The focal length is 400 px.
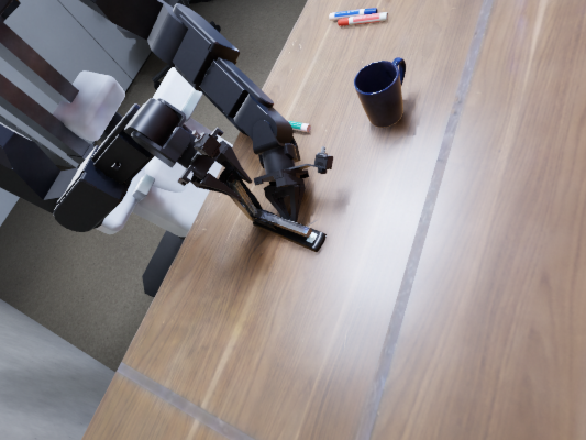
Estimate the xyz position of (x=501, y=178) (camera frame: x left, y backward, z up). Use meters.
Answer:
(-0.335, -0.660, 0.066)

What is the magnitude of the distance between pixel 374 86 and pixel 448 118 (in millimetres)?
151

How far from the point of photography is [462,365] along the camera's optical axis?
0.557 metres

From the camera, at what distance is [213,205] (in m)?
0.872

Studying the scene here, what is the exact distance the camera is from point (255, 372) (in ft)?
2.163

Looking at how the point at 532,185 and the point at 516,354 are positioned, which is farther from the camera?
the point at 532,185

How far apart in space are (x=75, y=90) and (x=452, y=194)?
91.6cm

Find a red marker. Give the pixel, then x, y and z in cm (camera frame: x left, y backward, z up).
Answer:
[357, 19], at (-15.3, -95.5, 47.8)

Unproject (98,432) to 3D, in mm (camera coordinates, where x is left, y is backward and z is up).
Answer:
(361, -715, -394)

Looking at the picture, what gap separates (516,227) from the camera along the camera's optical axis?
2.024 feet

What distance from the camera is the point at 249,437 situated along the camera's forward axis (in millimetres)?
614

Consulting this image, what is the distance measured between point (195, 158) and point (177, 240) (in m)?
1.182

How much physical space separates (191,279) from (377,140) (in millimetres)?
464

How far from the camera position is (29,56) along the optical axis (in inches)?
34.37

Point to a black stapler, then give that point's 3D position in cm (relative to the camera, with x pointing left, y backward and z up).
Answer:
(294,235), at (-0.1, -74.0, -3.0)

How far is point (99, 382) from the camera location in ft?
4.997

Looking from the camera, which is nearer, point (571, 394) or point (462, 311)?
point (571, 394)

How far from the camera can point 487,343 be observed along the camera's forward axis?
0.559m

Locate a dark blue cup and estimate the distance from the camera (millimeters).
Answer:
(388, 106), 737 millimeters

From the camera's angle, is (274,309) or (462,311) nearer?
(462,311)
